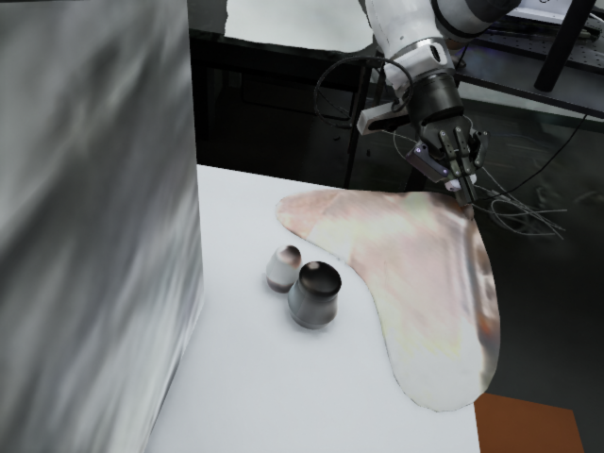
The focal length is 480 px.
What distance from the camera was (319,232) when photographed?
0.654 metres

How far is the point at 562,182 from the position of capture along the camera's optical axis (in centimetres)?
198.2

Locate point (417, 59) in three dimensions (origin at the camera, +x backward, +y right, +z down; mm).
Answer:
(-613, 147, -211)

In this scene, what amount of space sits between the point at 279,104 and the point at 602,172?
1428 mm

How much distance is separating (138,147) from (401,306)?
38.5 centimetres

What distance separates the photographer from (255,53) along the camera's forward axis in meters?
1.137

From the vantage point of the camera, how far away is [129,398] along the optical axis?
0.366 meters

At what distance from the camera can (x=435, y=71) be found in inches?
25.74

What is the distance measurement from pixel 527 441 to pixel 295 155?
1228mm

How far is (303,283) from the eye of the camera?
0.509 metres

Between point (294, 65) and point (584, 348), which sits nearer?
point (294, 65)

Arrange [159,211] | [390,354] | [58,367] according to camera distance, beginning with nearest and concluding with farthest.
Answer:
[58,367] → [159,211] → [390,354]

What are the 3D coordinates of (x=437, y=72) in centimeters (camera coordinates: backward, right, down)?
(-66.0, 18.5, -21.1)

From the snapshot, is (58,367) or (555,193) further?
(555,193)

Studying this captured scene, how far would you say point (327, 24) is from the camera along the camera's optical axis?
3.205ft

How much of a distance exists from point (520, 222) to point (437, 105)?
1.279 meters

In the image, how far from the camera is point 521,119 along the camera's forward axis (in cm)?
233.5
